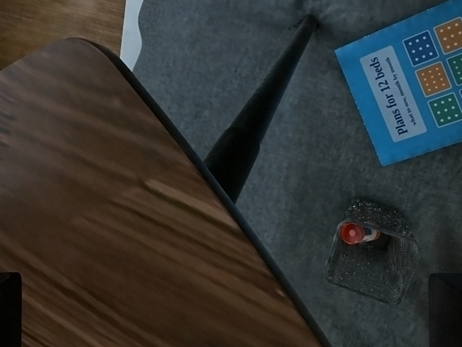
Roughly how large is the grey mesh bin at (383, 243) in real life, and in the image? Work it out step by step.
True size: about 12.9 cm
Edges: (359, 295), (390, 208)
Apparent size = sqrt((390 - 359)^2 + (295 - 208)^2) = 92 px
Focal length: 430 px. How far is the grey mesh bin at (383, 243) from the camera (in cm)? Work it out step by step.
Distance from the camera = focal length * true size / apparent size = 430 * 12.9 / 92 = 60.3 cm
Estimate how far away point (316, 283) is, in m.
0.669
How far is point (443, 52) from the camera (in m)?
0.493
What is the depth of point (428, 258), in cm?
63.2
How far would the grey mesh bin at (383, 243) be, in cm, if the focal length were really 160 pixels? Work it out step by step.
Distance from the camera = focal length * true size / apparent size = 160 * 12.9 / 92 = 22.4 cm
